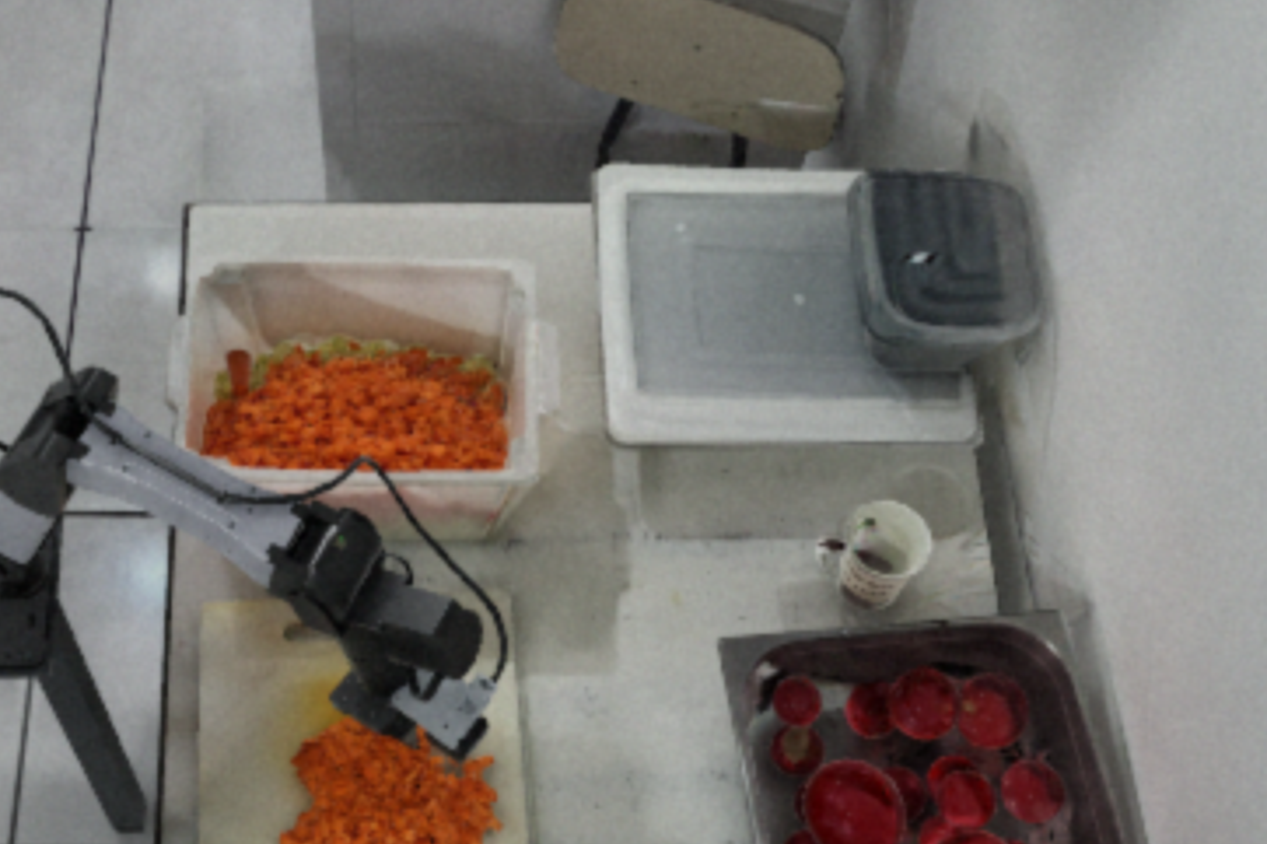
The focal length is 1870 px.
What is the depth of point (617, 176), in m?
2.001
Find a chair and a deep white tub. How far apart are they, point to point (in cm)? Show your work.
Chair: at (603, 47), depth: about 239.4 cm
Deep white tub: at (225, 316), depth: about 190.5 cm
Gap in the image plane: about 56.5 cm
Depth gap = 239.4 - 190.5 = 48.9 cm
Distance = sqrt(gap in the image plane^2 + depth gap^2) = sqrt(56.5^2 + 48.9^2) = 74.7 cm
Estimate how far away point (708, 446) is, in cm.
186.5
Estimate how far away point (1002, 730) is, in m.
1.726
